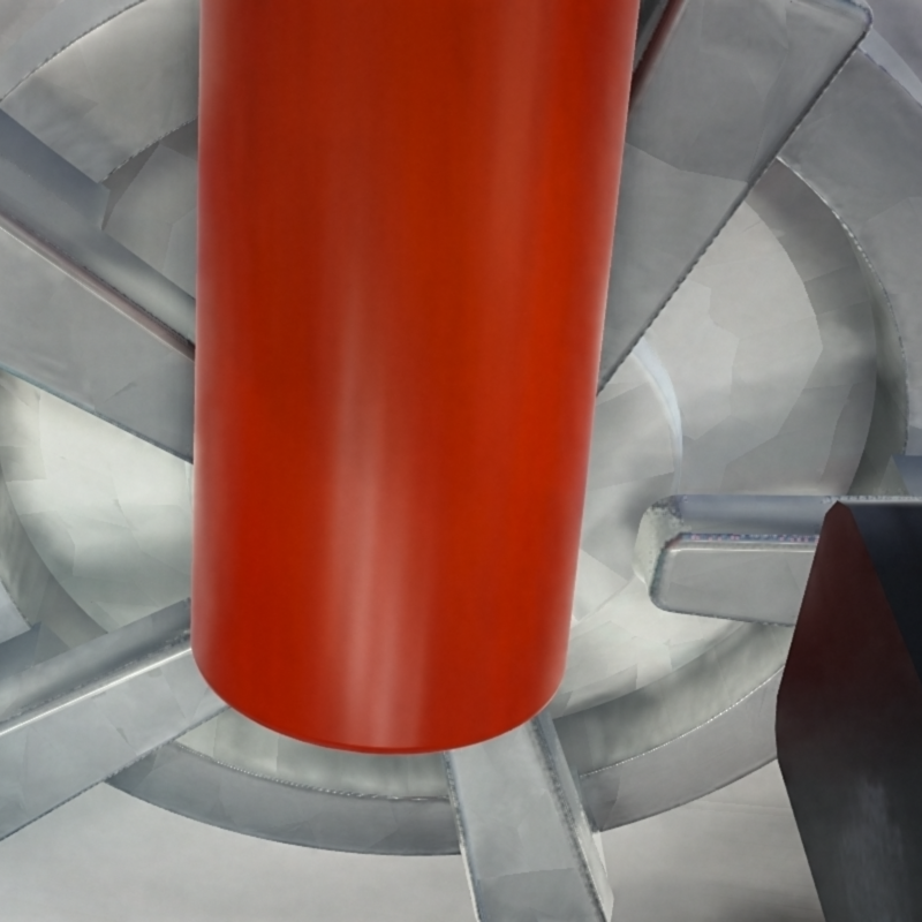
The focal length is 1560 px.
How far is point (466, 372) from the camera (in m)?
0.12
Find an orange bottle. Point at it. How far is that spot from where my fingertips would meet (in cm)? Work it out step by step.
Where the fingertips would meet: pixel (388, 575), depth ≈ 10.0 cm
Orange bottle: pixel (446, 182), depth ≈ 11.3 cm
Ahead = object depth − fingertip depth = 11.3 − 10.0 = 1.3 cm
Right of the fingertips ≈ 0.5 cm
Down from the fingertips ≈ -2.8 cm
Distance = √(ahead² + right² + down²) = √(1.3² + 0.5² + (-2.8)²) = 3.1 cm
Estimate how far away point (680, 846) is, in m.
0.23
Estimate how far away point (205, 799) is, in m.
0.21
